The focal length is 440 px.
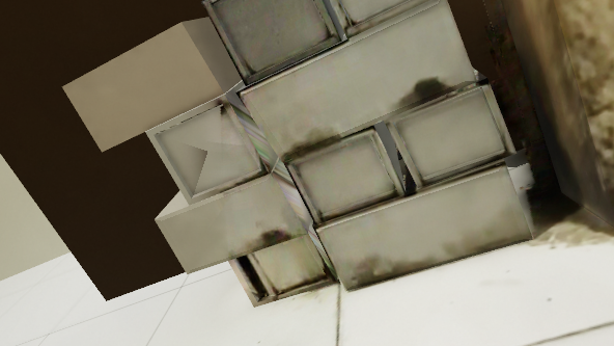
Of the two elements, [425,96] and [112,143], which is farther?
[112,143]

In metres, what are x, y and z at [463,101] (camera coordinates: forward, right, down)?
(0.441, 0.155, -0.071)

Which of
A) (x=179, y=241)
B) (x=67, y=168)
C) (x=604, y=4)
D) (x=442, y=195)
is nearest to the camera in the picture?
(x=604, y=4)

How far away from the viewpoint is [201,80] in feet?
1.551

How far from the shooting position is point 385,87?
1.435 feet

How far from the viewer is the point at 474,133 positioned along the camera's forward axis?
0.453 meters

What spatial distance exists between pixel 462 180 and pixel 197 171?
293 mm

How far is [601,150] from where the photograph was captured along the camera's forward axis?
0.405 metres

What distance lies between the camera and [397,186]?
0.478 meters

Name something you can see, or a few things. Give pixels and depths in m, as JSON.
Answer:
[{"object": "grey rectangular box", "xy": [423, 144], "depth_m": 0.464}]

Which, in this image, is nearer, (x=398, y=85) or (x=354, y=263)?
(x=398, y=85)

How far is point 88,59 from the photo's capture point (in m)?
0.679

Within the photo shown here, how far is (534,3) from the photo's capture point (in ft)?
1.290

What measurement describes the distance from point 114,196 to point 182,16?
335 millimetres

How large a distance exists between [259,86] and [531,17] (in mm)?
264

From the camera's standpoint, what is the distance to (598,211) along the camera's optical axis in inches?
17.92

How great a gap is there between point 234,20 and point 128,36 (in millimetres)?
298

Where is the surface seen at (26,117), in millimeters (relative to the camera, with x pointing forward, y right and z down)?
(729, -464, -91)
